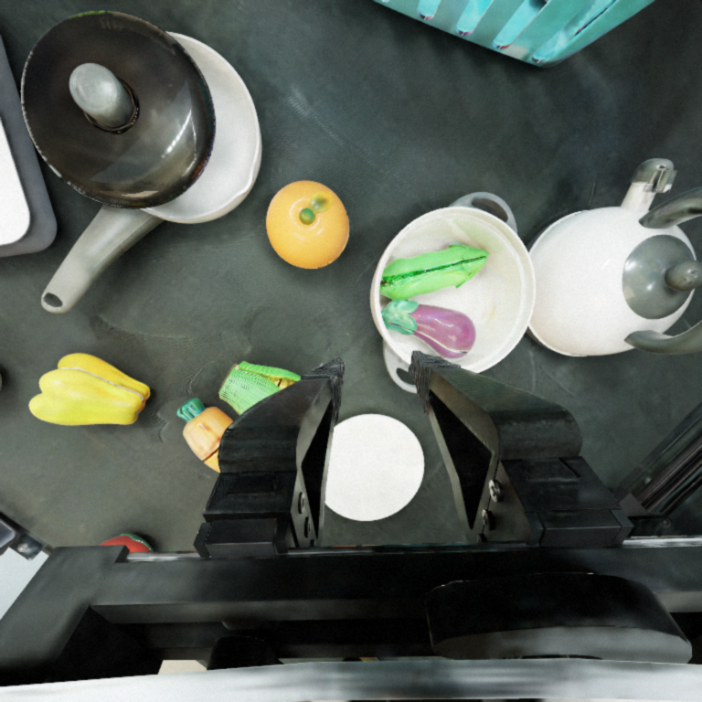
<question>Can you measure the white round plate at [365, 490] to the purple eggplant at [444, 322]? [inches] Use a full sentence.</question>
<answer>The distance of the white round plate at [365, 490] from the purple eggplant at [444, 322] is about 6.6 in.</answer>
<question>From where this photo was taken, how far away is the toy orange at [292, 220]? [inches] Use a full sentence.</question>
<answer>From the lens, the toy orange at [292, 220] is about 7.8 in away.</answer>
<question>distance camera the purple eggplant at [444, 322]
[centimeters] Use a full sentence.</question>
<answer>From the lens, the purple eggplant at [444, 322] is about 23.4 cm away.</answer>
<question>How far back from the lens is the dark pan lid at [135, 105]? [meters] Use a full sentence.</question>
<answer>The distance between the lens and the dark pan lid at [135, 105] is 0.186 m.</answer>
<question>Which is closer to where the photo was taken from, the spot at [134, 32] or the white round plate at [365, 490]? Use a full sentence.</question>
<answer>Comparing how far the spot at [134, 32] and the white round plate at [365, 490] are from the camera, the nearer is the spot at [134, 32].</answer>
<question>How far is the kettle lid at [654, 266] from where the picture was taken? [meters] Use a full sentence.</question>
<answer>The kettle lid at [654, 266] sits 0.200 m from the camera.</answer>
